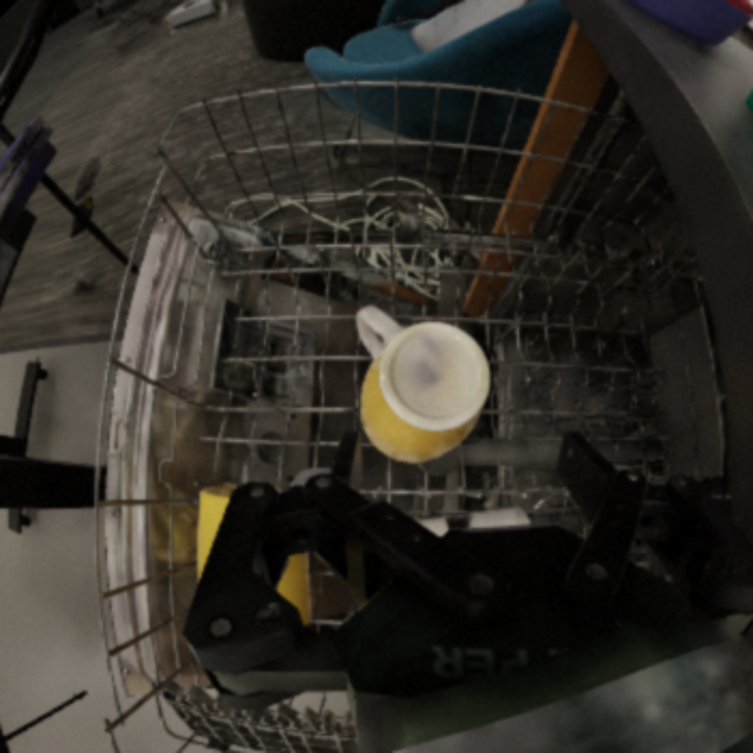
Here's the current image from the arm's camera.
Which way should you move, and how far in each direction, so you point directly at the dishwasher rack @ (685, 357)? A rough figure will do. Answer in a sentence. In the wrist camera view, aligning the jaws with the dishwasher rack @ (685, 357) takes a move of 26 cm to the right and 1 cm up.
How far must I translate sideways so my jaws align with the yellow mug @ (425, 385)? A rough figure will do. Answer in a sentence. The lateral shift required before the jaws line up with the yellow mug @ (425, 385) is 1 cm to the left.
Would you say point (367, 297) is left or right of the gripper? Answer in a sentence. With respect to the fingers, point (367, 297) is located on the left.
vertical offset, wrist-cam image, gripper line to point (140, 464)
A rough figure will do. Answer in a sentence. The end-effector-frame vertical offset from the gripper line to point (140, 464) comes out to 9 cm down.
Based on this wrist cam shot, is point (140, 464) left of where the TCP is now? yep
